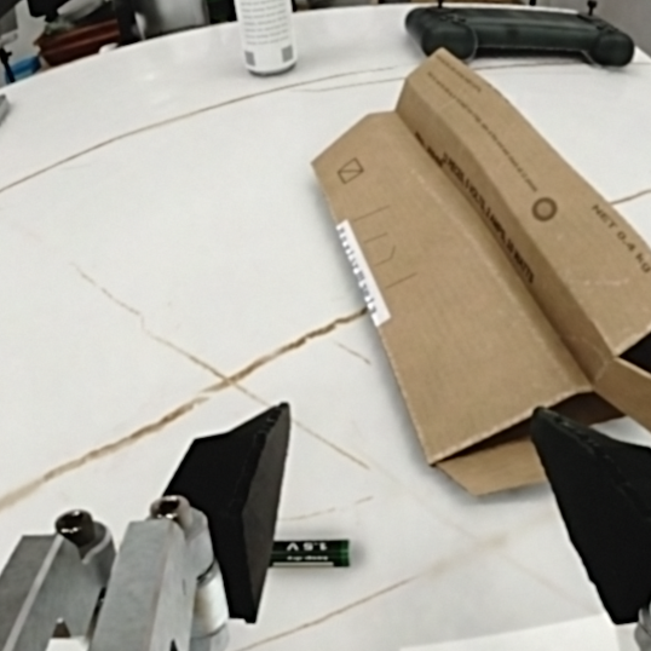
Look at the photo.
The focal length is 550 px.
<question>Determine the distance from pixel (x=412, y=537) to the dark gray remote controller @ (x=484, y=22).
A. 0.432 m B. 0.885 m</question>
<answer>A. 0.432 m</answer>
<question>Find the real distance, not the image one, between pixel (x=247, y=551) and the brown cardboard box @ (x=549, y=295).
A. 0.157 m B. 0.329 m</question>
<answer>A. 0.157 m</answer>
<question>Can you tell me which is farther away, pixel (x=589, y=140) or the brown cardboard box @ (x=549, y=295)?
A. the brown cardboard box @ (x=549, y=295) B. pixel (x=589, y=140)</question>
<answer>B. pixel (x=589, y=140)</answer>
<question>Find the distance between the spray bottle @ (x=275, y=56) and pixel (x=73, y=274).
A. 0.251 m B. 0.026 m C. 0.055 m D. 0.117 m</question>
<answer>A. 0.251 m</answer>
